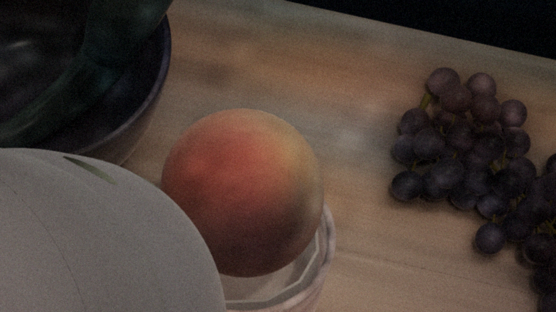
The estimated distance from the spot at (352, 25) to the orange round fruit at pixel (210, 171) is 283 mm.
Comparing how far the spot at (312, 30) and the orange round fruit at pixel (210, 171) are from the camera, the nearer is the orange round fruit at pixel (210, 171).
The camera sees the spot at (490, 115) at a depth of 1154 mm.
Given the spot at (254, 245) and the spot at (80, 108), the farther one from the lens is the spot at (80, 108).
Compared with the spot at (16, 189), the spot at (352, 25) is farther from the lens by 718 mm.
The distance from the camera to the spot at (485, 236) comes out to 1126 mm.
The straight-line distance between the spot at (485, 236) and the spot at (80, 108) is 222 mm.
